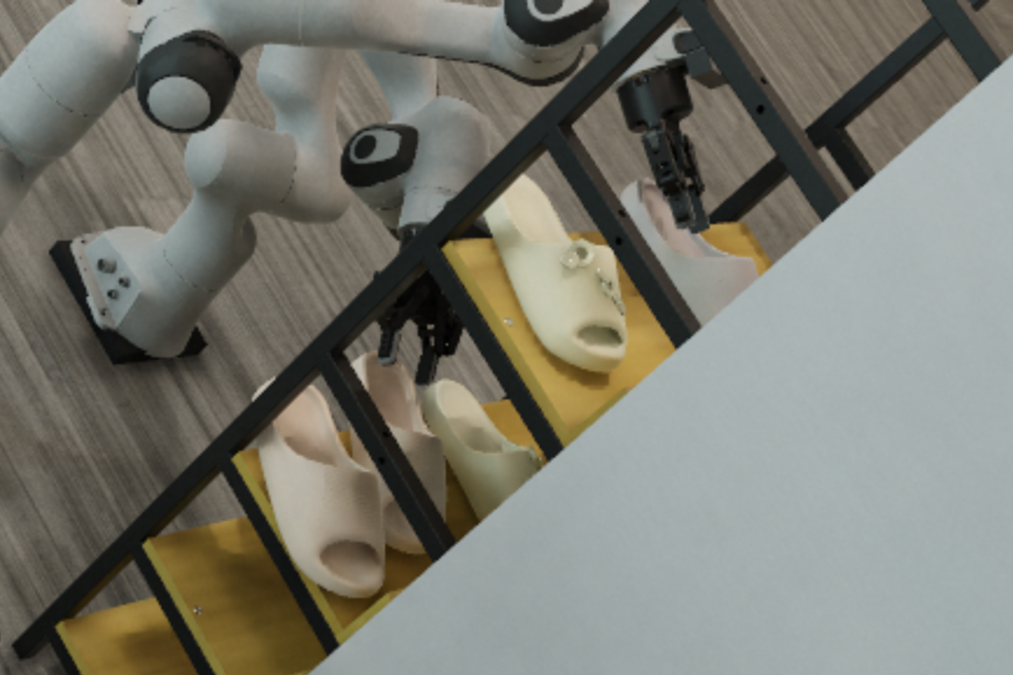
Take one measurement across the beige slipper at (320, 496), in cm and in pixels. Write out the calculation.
Actual span ~ 11.7 cm
Opposite edges: (273, 510), (377, 480)
Span in the image = sqrt((377 - 273)**2 + (510 - 480)**2) = 108 px
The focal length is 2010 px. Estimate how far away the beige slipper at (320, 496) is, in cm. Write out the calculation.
Distance from the camera = focal length * actual span / span in the image = 2010 * 11.7 / 108 = 217.8 cm
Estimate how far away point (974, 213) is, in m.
1.528
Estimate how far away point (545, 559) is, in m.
1.822
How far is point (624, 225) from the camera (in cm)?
186.9
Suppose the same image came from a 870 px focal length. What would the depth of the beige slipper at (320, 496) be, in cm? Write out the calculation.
Distance from the camera = focal length * actual span / span in the image = 870 * 11.7 / 108 = 94.2 cm
